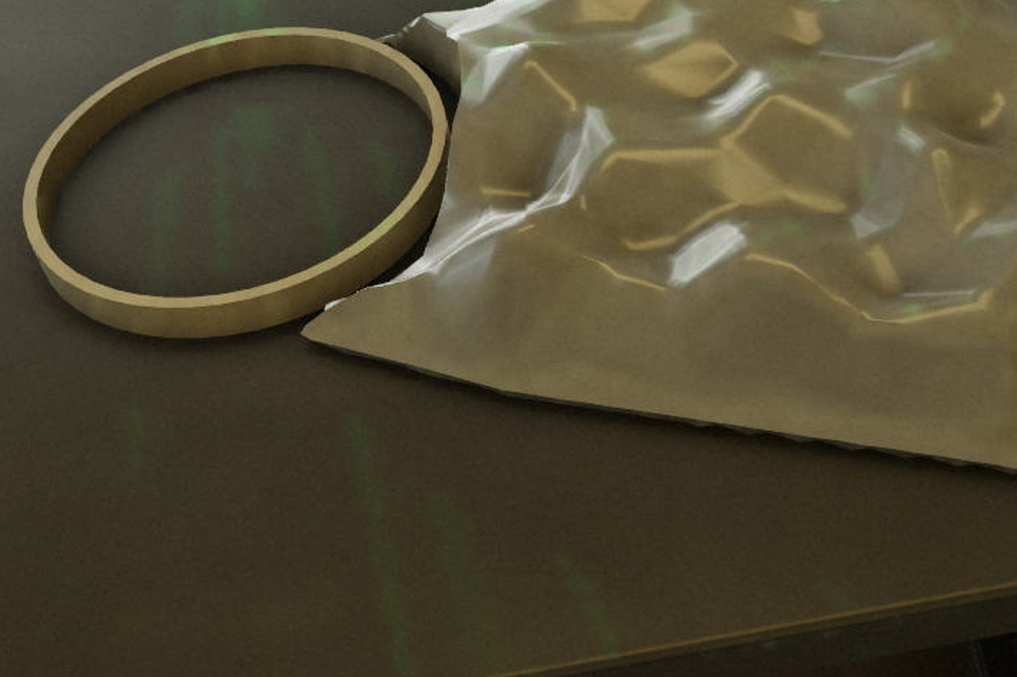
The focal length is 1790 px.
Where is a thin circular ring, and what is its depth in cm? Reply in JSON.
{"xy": [171, 318], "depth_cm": 20.3}
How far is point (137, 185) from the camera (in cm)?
22.7
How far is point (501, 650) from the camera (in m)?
0.170
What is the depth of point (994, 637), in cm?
85.1
